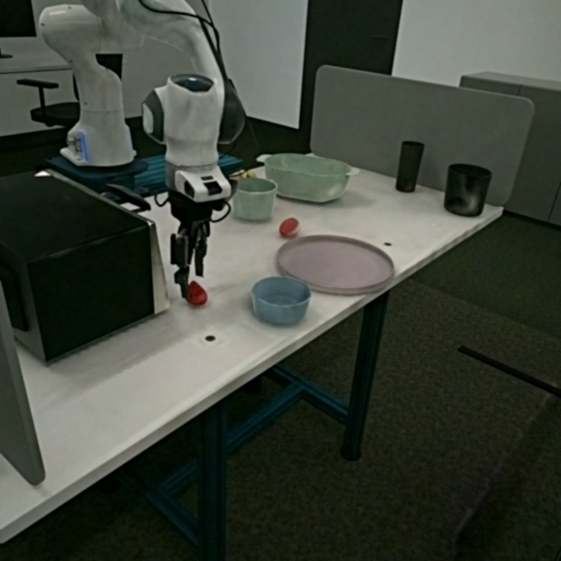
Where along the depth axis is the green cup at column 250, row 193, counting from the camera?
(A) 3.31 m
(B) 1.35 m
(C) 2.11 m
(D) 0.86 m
B
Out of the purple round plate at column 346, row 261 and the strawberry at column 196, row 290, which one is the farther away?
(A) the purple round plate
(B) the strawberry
A
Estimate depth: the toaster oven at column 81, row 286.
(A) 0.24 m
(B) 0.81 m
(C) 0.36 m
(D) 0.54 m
B
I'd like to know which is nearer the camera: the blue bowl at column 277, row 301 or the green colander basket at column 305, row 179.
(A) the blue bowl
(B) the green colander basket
A
